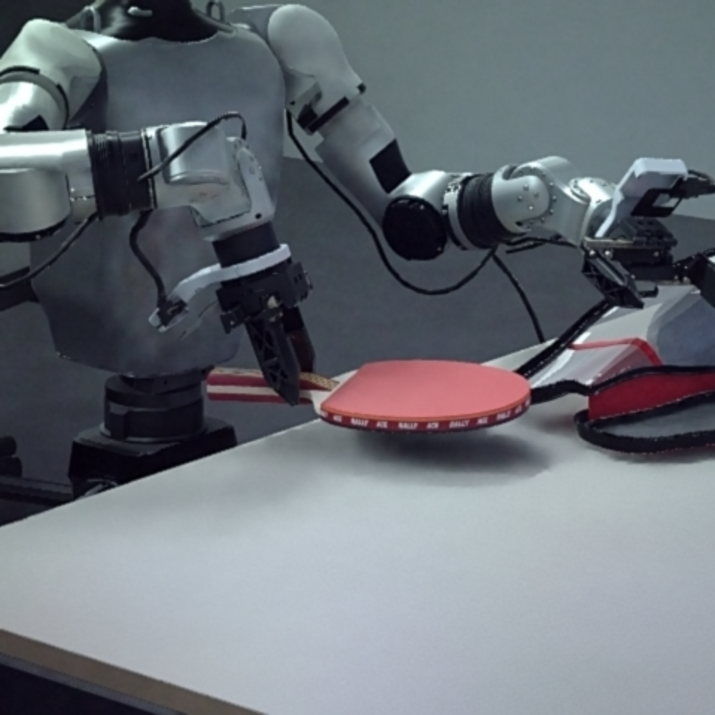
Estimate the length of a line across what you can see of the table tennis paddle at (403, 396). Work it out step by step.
Physical size ≈ 18.1 cm
Endpoints: (299, 396), (529, 396)
Size in the image = 529 − 299 = 230 px
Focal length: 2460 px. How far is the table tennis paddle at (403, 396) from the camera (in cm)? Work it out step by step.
Distance = focal length × physical size ÷ size in the image = 2460 × 18.1 ÷ 230 = 193.6 cm
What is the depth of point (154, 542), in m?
1.65
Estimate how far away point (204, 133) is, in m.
1.79
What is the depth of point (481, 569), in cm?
161.3
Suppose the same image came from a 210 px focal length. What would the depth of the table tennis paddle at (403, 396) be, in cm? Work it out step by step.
Distance = focal length × physical size ÷ size in the image = 210 × 18.1 ÷ 230 = 16.5 cm
